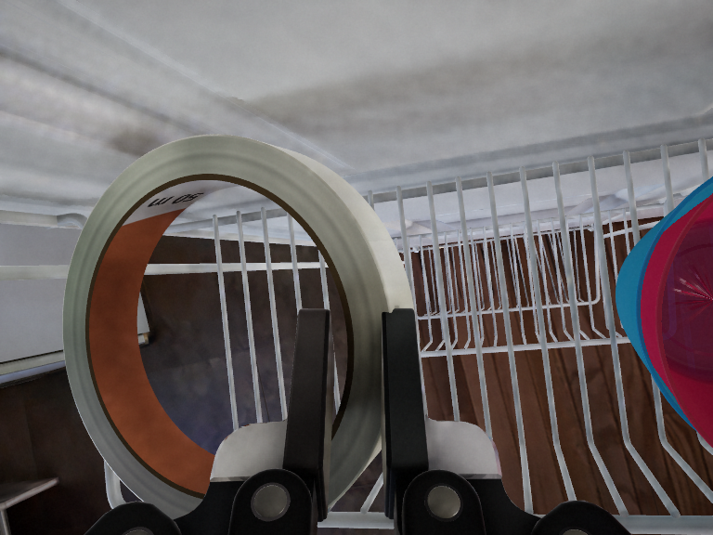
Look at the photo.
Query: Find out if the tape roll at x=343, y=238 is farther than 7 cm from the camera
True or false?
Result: true
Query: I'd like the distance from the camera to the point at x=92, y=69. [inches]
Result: It's 4.5 in away.
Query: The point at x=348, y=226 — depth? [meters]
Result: About 0.113 m.
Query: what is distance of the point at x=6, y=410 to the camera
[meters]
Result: Around 1.258 m.
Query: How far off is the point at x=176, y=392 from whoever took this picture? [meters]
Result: About 1.140 m.
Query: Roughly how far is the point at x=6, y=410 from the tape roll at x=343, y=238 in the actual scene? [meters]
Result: Around 1.454 m, point to point.
